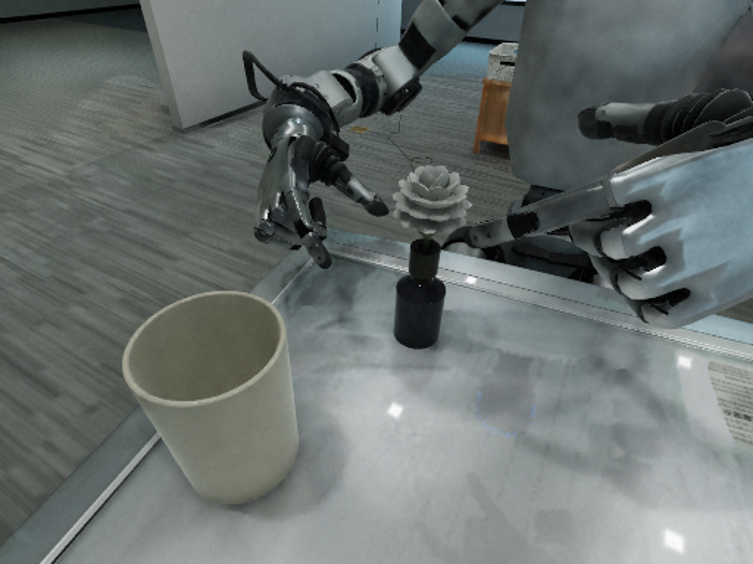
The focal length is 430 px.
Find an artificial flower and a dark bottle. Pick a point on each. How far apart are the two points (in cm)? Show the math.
Artificial flower: at (443, 204), depth ≈ 28.3 cm
Dark bottle: at (414, 332), depth ≈ 36.4 cm
Offset in the image plane ≈ 9.5 cm
Depth offset = 36.4 − 28.3 = 8.1 cm
Total distance = √(offset in the image plane² + depth offset²) = √(9.5² + 8.1²) = 12.5 cm
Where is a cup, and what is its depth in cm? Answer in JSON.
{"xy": [247, 416], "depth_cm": 22.0}
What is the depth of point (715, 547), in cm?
25.8
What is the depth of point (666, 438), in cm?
31.4
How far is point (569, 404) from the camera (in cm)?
33.5
